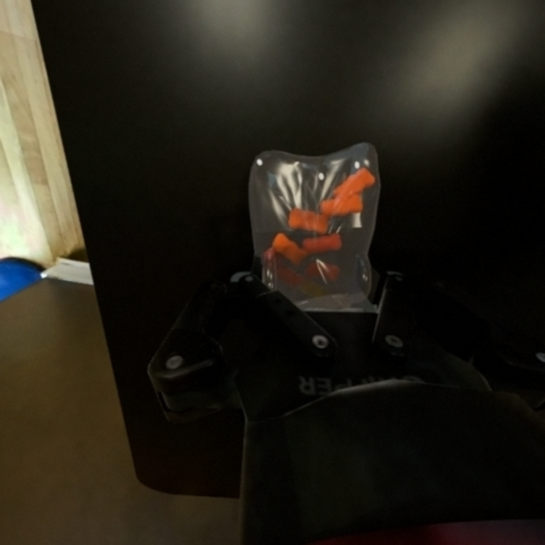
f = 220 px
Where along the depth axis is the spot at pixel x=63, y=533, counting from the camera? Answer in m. Around 0.359 m.
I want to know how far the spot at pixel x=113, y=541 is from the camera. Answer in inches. Around 14.3 in.
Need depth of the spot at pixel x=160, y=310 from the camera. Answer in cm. Around 20.8 cm.
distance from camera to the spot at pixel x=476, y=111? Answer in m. Around 0.136 m.
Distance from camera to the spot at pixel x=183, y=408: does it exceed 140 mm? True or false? False.
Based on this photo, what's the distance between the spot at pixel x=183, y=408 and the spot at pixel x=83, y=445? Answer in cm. Around 62.3 cm.
